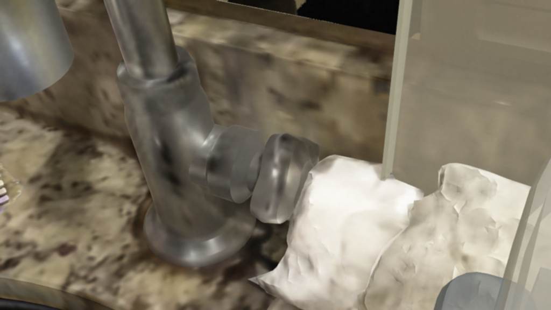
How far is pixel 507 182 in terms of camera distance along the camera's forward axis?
197 millimetres

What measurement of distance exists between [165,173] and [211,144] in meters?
0.022

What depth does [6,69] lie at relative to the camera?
0.123 meters

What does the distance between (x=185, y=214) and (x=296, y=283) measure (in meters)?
0.059

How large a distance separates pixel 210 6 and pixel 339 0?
62 mm

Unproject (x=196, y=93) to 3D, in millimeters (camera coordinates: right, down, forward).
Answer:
(-29, -23, 225)

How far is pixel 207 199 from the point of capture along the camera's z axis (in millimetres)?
254

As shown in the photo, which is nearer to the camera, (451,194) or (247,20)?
(451,194)

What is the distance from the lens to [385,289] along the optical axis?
0.690 ft

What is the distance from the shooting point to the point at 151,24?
20.0cm

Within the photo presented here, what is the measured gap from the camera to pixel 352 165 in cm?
23.4

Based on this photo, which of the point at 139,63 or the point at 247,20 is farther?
the point at 247,20

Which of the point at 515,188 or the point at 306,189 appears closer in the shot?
the point at 515,188

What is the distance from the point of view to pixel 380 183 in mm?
228

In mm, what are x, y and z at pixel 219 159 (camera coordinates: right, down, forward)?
(-21, 2, 230)

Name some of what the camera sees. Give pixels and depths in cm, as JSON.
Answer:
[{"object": "dark grey tap", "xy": [220, 180], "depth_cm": 23.1}, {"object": "paper wad", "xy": [330, 224], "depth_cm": 20.4}]

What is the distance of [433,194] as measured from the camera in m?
0.208

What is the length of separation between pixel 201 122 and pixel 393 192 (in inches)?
3.01
